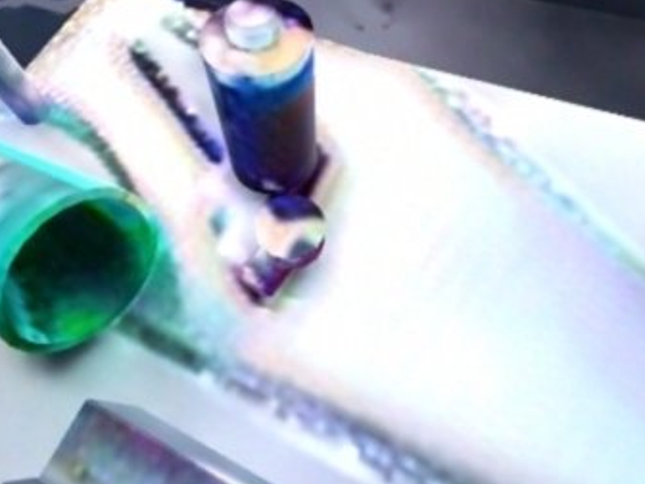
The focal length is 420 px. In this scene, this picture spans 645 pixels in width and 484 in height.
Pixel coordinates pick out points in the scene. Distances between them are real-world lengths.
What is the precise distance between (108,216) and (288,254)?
6.2cm

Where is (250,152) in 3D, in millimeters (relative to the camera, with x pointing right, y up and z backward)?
(-23, 28, -130)

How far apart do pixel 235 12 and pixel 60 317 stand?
4.01 inches

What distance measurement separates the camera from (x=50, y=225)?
0.447 feet

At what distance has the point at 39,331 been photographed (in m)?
0.111

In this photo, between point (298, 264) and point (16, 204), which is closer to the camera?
point (16, 204)

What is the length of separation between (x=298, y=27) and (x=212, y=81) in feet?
0.088

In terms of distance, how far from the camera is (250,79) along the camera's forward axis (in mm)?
102

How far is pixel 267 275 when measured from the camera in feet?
0.410

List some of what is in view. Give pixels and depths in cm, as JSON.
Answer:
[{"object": "dark thread spool", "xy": [265, 83], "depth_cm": 10.4}, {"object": "green thread spool", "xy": [12, 204], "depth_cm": 9.3}]

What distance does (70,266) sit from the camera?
0.133m

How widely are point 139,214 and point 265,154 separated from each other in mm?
43

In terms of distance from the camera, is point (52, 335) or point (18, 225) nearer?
point (18, 225)

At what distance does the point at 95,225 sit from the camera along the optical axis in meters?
0.133

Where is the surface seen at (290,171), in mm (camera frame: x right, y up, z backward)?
(-11, 24, -142)

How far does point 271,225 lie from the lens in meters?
0.123

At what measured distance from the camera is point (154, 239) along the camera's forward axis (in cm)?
13.0
